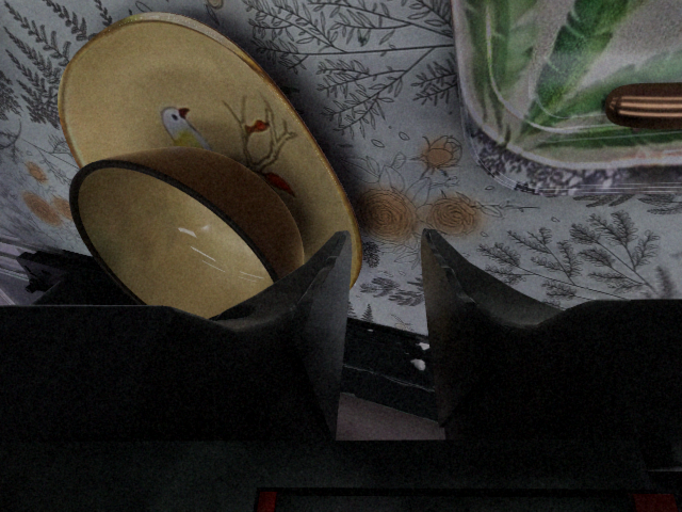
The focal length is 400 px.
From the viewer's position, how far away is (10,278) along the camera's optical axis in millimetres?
596

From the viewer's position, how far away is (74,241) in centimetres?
42.7

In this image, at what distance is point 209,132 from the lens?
9.33 inches

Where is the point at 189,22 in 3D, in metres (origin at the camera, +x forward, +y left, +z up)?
(0.177, 0.065, 0.100)

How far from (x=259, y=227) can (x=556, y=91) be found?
0.138 m

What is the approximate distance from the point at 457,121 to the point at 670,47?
0.267 ft

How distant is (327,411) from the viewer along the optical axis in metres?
0.106

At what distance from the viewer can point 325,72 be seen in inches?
7.79

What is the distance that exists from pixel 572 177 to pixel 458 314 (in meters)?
0.117

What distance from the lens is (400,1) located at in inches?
6.48

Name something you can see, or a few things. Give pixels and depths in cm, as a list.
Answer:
- brown utensil (633, 109): 14.1 cm

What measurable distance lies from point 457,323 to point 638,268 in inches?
6.71

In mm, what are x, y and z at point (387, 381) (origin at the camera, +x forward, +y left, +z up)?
(372, -44, -117)

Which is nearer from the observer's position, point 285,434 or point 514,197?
point 285,434

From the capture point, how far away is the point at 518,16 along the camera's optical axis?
0.144 metres

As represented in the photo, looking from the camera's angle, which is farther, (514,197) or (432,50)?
(514,197)

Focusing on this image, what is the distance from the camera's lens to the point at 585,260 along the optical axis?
0.206m

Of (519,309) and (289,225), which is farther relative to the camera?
(289,225)
